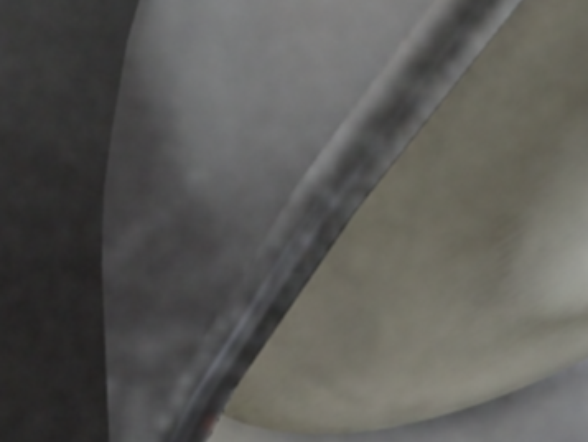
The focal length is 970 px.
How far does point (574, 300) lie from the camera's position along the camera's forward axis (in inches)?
9.04

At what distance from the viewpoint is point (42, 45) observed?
0.15 m

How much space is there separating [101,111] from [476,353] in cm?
10.5

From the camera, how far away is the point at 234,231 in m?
0.06

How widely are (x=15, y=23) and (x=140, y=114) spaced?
0.07 metres

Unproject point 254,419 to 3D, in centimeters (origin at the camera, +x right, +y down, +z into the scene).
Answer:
(-0.8, 4.0, 19.3)

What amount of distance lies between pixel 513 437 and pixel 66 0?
16.6 centimetres

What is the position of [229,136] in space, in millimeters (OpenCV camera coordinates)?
(-4, -6, 67)

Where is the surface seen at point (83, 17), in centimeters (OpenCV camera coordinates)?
(-3.4, -3.3, 15.5)

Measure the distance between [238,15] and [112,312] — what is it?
0.04 metres

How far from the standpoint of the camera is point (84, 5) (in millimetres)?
154

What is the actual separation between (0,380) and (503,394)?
130mm

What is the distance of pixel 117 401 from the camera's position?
90mm

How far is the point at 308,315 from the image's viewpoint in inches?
6.72

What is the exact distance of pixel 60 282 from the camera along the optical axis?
213mm

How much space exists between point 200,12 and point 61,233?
129 millimetres

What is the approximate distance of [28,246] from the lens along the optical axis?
196 mm

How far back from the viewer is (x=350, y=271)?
6.53 inches
